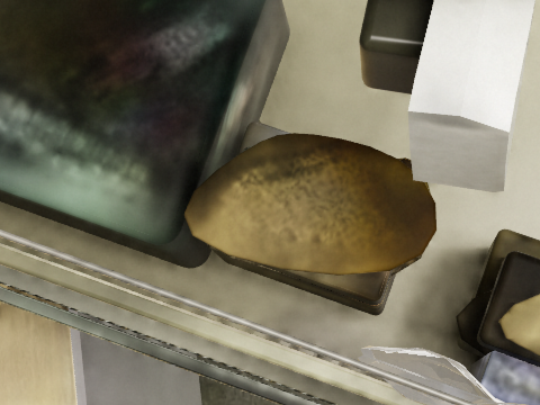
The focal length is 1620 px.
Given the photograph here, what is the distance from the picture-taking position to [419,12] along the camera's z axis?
31.1cm

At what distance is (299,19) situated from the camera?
0.81 meters

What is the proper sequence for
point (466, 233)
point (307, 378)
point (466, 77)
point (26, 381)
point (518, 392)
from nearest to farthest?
point (466, 77) → point (518, 392) → point (307, 378) → point (466, 233) → point (26, 381)

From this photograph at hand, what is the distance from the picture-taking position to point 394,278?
775mm

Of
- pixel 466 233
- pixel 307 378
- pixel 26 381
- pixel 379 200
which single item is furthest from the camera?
pixel 26 381

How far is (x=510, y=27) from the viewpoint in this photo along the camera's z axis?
29.9 centimetres

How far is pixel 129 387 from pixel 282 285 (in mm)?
494

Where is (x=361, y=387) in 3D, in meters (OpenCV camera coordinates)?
(0.034, 0.070, 0.611)

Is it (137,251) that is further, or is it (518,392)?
(137,251)

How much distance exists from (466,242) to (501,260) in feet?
0.25

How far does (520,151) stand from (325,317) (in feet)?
0.41

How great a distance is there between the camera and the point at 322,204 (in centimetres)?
67.2

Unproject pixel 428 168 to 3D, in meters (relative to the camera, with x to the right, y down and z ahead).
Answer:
(0.032, -0.007, 0.325)

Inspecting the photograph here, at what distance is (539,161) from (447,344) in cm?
10.0

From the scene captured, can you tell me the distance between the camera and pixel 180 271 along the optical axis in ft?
2.61

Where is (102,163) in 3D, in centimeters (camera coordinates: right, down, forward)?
(-7.0, -1.6, 67.8)

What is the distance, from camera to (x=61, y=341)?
93.3cm

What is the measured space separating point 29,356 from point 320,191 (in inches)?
12.54

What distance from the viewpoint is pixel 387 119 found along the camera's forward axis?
79.7cm

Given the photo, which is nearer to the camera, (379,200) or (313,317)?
(379,200)

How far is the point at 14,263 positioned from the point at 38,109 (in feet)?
0.28

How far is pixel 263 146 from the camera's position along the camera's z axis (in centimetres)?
67.9
